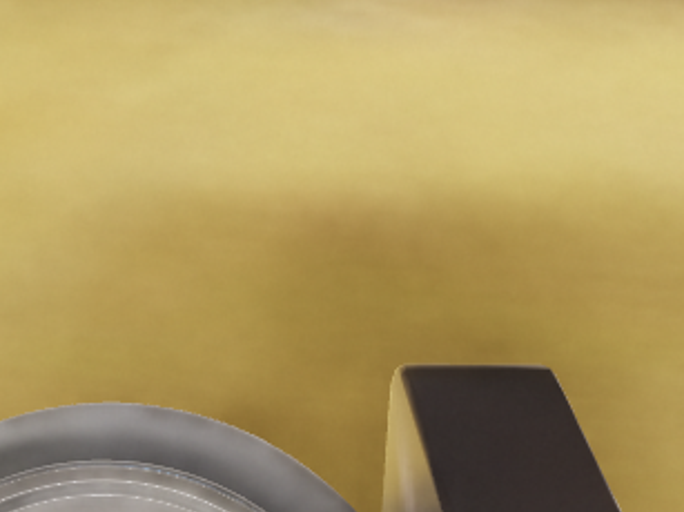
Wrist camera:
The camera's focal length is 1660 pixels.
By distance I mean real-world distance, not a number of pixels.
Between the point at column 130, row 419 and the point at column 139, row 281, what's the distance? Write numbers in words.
six centimetres
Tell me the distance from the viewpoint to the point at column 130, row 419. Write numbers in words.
seven centimetres
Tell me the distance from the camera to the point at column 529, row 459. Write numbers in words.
seven centimetres
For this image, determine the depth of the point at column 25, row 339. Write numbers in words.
thirteen centimetres
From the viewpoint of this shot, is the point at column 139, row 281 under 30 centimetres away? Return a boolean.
true
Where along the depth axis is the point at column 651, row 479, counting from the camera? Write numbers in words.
thirteen centimetres
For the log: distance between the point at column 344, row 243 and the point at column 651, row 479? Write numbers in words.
three centimetres
